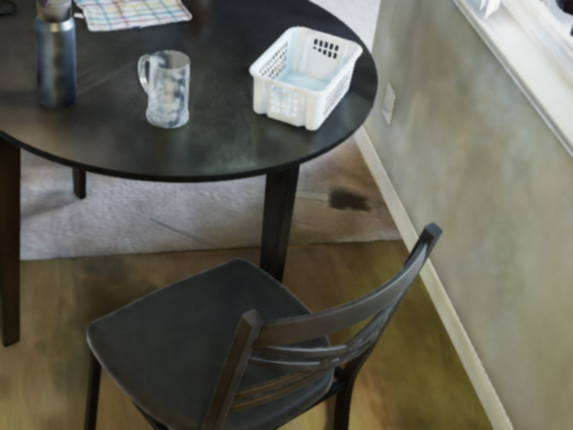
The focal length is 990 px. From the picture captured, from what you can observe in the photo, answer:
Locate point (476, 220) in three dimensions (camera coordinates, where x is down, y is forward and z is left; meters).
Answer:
(0.016, 2.693, -0.517)

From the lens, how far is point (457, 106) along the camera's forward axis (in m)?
2.778

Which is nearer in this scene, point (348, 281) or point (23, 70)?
point (23, 70)

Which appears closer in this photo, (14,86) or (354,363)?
(354,363)

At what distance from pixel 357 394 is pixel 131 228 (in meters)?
0.930

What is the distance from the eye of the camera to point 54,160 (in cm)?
211.7

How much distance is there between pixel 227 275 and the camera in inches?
89.90

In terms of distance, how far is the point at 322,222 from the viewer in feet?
10.734

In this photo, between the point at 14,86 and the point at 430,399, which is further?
the point at 430,399

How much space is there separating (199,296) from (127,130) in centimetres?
40.5

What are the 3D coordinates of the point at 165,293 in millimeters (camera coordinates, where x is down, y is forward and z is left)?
(175, 2218, 271)

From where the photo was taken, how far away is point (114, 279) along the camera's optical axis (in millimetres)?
2947

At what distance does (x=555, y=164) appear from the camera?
2.264 meters

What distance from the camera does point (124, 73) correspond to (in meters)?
2.410

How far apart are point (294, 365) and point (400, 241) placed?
1566mm

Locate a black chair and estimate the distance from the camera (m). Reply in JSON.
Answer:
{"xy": [206, 346], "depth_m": 2.090}

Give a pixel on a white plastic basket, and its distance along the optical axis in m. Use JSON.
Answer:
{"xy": [289, 103], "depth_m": 2.265}

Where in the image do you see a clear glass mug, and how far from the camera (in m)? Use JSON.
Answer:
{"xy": [170, 94], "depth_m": 2.187}

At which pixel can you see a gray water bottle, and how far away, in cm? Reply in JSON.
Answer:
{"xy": [62, 87], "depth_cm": 221.7}

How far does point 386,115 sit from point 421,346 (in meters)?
0.861

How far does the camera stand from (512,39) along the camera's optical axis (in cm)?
248.3
